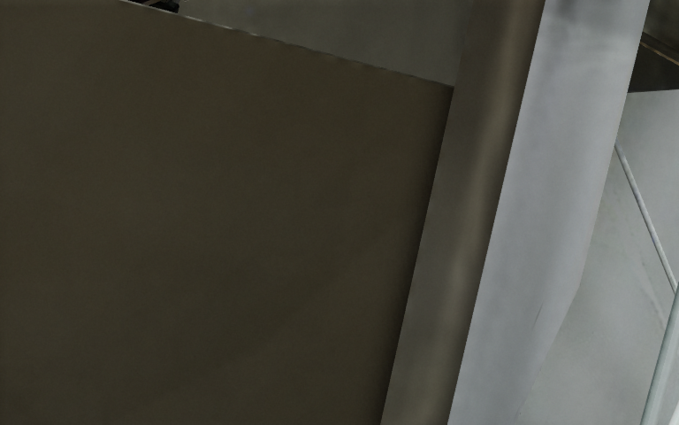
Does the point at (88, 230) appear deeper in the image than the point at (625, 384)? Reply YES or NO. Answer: NO
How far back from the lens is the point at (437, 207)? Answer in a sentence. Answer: It's 71.2 cm away.
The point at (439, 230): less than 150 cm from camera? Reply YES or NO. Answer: YES
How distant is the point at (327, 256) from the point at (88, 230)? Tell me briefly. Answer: Best guess: 7.6 cm.
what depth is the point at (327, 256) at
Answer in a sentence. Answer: Its depth is about 74.2 cm.
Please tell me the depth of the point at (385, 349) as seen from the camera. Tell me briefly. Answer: Depth: 74.7 cm.
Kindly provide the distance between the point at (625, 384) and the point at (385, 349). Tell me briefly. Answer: Roughly 195.3 cm.
